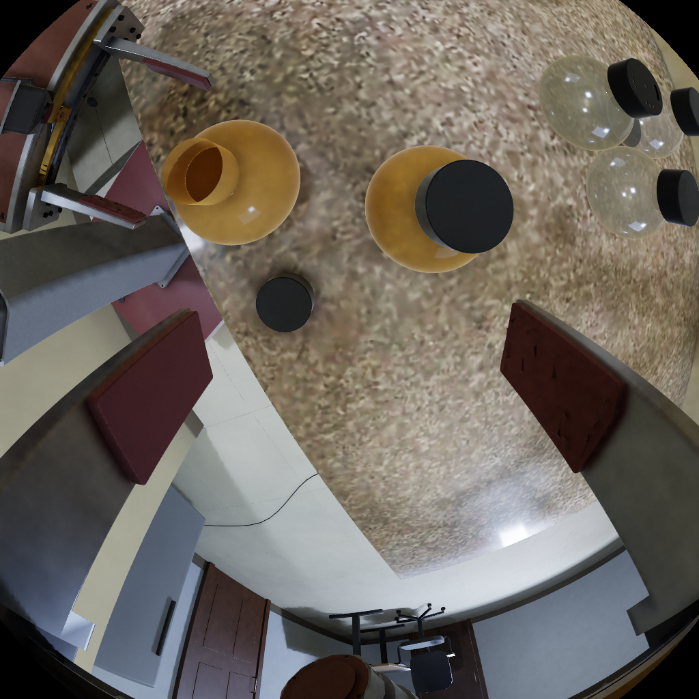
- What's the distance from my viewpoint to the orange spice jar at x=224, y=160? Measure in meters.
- about 0.107 m
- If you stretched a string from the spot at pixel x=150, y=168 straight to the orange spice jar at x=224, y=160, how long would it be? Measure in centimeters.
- about 84.3 cm
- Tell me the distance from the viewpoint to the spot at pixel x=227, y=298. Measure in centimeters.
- about 22.8 cm
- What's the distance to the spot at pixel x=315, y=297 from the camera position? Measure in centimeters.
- about 23.0 cm
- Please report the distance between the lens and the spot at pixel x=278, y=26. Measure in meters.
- about 0.135 m
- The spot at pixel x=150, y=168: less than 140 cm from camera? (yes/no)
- yes
